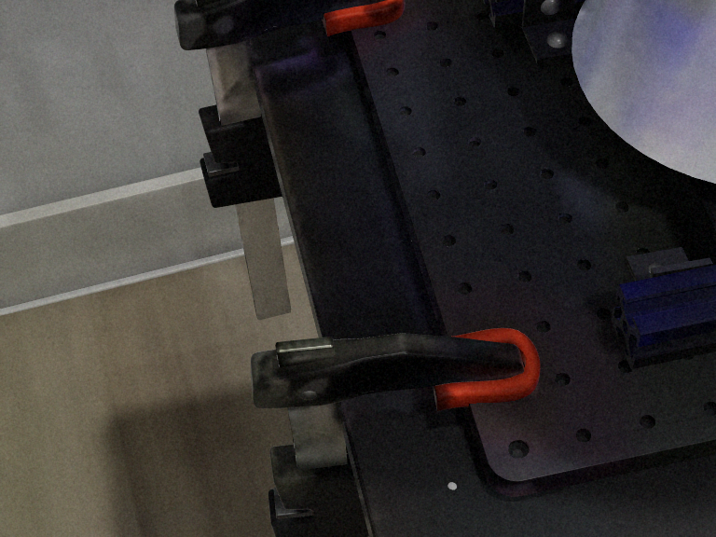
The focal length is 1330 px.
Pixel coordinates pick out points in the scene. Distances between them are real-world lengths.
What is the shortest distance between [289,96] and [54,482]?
887 mm

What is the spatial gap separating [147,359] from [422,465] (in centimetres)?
101.8

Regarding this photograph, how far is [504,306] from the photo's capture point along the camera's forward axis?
0.538 m

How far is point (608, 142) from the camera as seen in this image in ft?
1.931

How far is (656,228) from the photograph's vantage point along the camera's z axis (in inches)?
22.01

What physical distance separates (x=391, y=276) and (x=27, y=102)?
2.768 feet

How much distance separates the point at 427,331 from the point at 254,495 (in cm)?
88.5

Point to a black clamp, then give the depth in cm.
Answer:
(327, 482), 55.5 cm

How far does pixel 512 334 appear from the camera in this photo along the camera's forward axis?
0.522 m

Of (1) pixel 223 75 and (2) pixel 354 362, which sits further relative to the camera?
(1) pixel 223 75

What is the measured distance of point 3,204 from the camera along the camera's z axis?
1425 mm

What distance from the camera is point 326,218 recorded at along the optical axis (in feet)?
1.915

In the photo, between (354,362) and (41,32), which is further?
(41,32)

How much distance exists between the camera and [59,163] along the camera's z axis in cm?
140.0

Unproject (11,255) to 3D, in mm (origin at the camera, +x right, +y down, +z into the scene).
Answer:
(-381, -14, 1467)

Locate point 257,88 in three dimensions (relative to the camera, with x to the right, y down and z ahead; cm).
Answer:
(-4.8, -8.6, 63.4)

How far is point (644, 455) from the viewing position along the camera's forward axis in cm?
49.6
